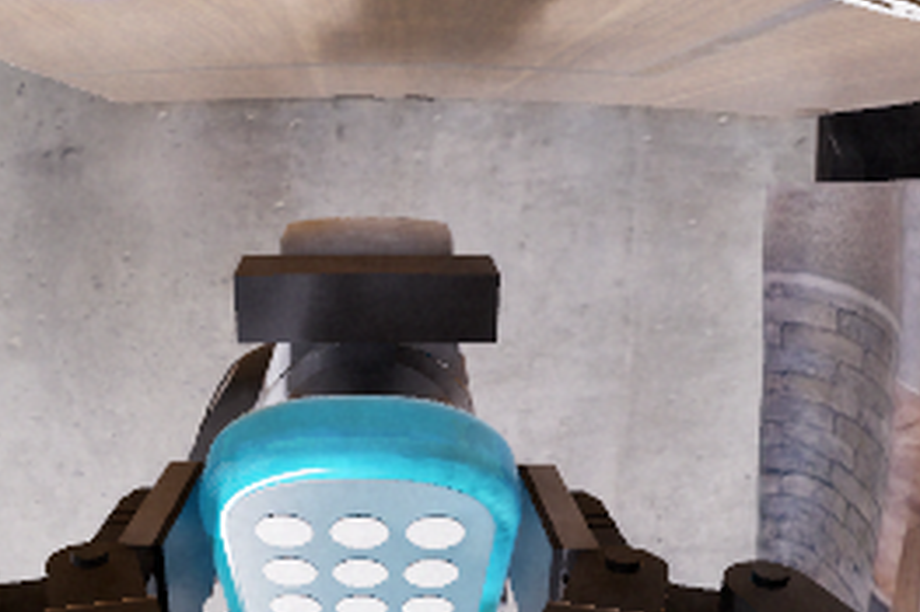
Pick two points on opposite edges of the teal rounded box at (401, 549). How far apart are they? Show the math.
Physical size: about 5.0 cm
Opposite edges: (209, 549), (514, 549)
Size in the image = 514 - 209 = 305 px
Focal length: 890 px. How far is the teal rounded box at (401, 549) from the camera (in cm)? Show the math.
Distance from the camera = focal length * physical size / size in the image = 890 * 5.0 / 305 = 14.6 cm
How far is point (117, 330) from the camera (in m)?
0.935
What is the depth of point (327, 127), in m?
0.899
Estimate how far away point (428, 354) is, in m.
0.338
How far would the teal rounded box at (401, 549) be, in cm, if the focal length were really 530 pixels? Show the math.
Distance from the camera = focal length * physical size / size in the image = 530 * 5.0 / 305 = 8.7 cm
